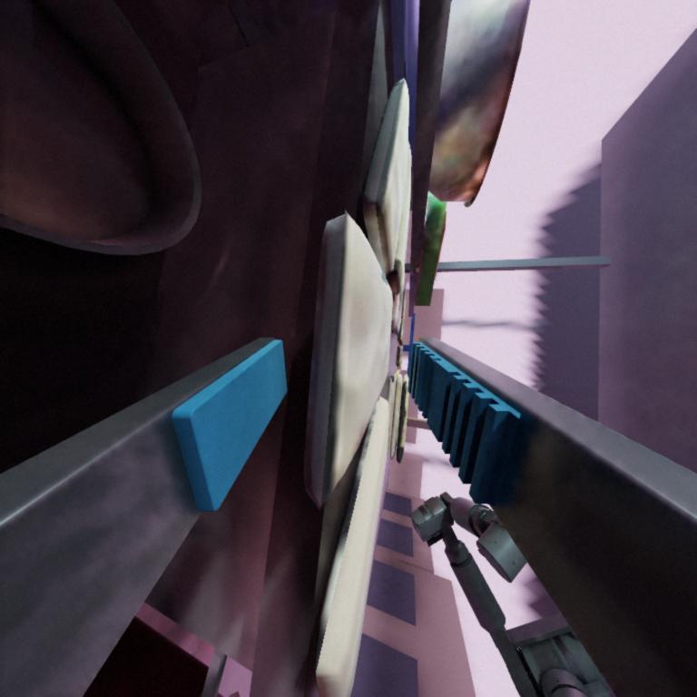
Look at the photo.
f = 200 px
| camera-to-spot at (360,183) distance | 0.122 m |
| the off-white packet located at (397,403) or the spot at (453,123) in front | the spot at (453,123) |
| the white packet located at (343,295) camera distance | 0.068 m |
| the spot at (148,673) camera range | 0.293 m |
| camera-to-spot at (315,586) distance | 0.103 m |
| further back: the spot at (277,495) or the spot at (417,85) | the spot at (417,85) |
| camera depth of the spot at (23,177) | 0.085 m |
